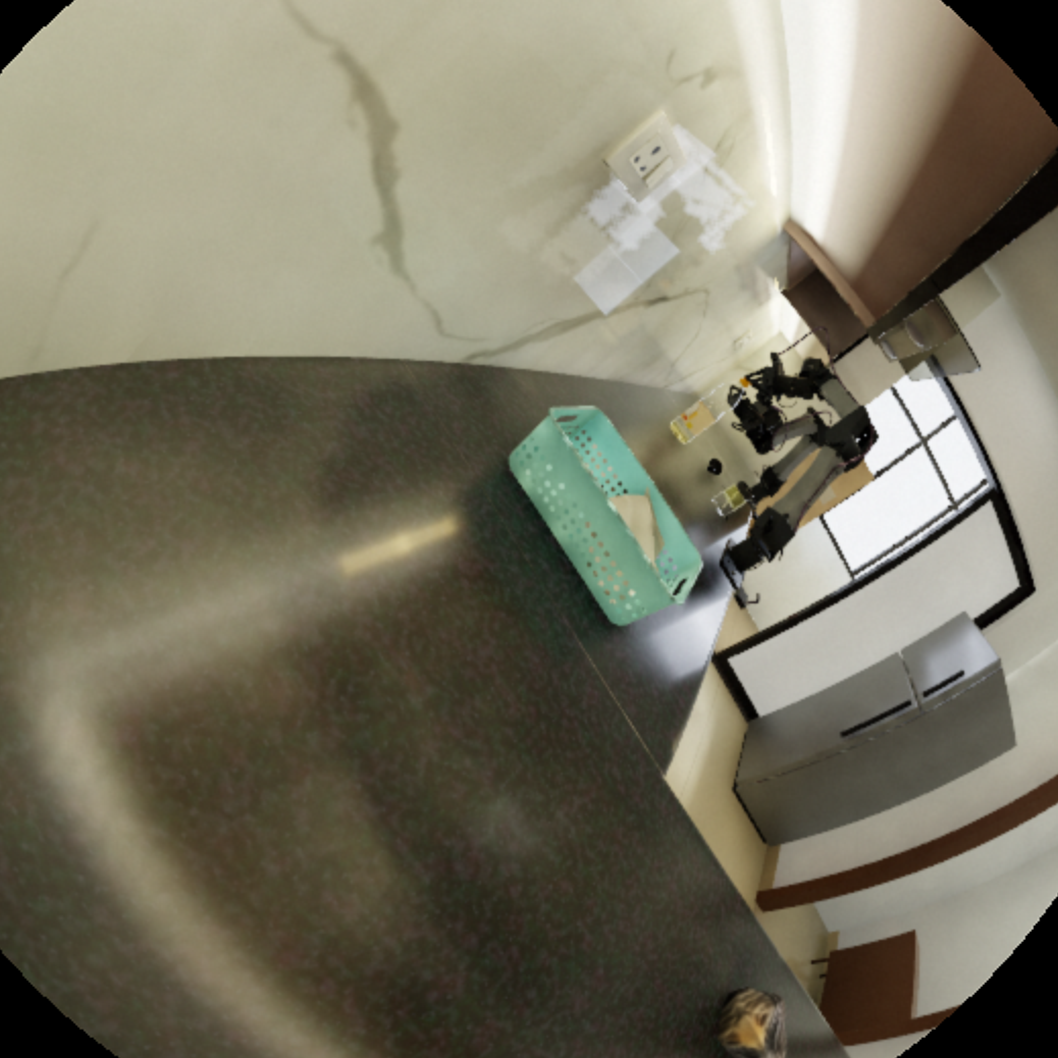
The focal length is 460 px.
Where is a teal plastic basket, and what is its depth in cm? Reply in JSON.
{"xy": [559, 461], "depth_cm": 50.0}
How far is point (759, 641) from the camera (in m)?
2.506
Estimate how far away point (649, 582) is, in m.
0.471
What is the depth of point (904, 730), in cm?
145.9
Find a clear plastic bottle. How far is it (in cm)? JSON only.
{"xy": [690, 429], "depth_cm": 126.9}
